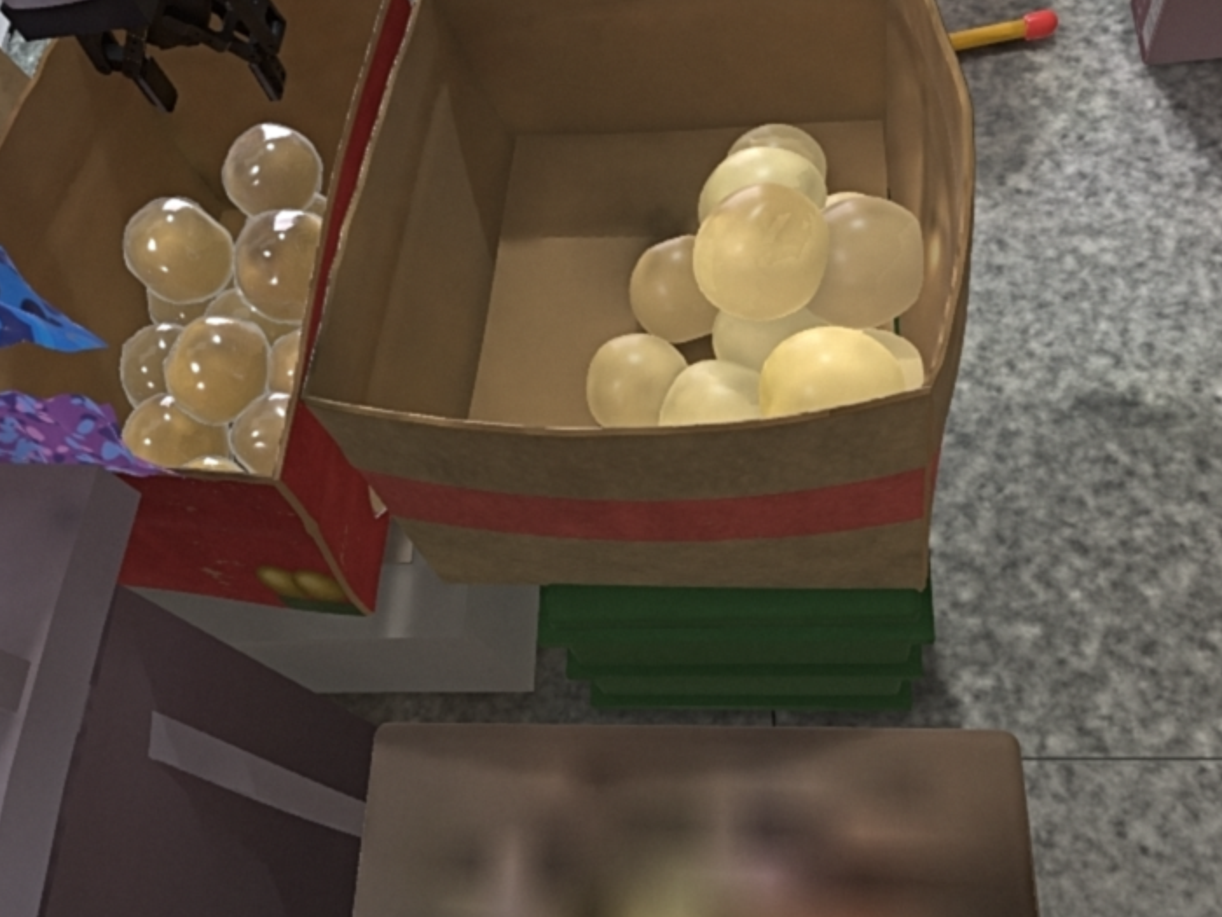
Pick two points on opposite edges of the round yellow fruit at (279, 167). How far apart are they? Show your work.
Actual size ≈ 8.0 cm
Edge pixels: (222, 175), (321, 162)
Size in pixels = √((321 - 222)² + (175 - 162)²) = 100 px
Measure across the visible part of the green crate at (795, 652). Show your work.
Actual size ≈ 28.7 cm
Edge pixels: (567, 660), (933, 630)
Size in pixels = √((933 - 567)² + (660 - 630)²) = 367 px
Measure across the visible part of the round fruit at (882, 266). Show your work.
Actual size ≈ 6.1 cm
Edge pixels: (827, 257), (923, 273)
Size in pixels = √((923 - 827)² + (273 - 257)²) = 97 px
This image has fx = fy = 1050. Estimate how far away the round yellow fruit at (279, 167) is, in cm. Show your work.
Distance = focal length · actual size / size in pixels = 1050 · 8.0 / 100 = 84.0 cm
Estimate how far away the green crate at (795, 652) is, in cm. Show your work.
Distance = focal length · actual size / size in pixels = 1050 · 28.7 / 367 = 82.1 cm
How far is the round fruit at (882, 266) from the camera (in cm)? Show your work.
Distance = focal length · actual size / size in pixels = 1050 · 6.1 / 97 = 66.0 cm
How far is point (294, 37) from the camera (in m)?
0.824
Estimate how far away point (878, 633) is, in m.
0.724
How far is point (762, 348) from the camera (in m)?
0.691
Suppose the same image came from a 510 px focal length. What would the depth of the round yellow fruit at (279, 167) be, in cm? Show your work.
Distance = focal length · actual size / size in pixels = 510 · 8.0 / 100 = 40.8 cm
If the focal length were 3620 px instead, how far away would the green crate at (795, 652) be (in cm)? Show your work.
Distance = focal length · actual size / size in pixels = 3620 · 28.7 / 367 = 283.1 cm
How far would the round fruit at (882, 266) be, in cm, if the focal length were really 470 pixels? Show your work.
Distance = focal length · actual size / size in pixels = 470 · 6.1 / 97 = 29.6 cm
